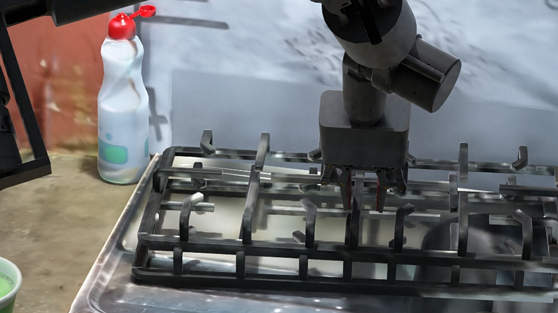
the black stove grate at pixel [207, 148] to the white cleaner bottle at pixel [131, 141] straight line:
0.4 ft
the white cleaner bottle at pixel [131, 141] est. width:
0.2 ft
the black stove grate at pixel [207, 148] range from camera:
7.2 ft
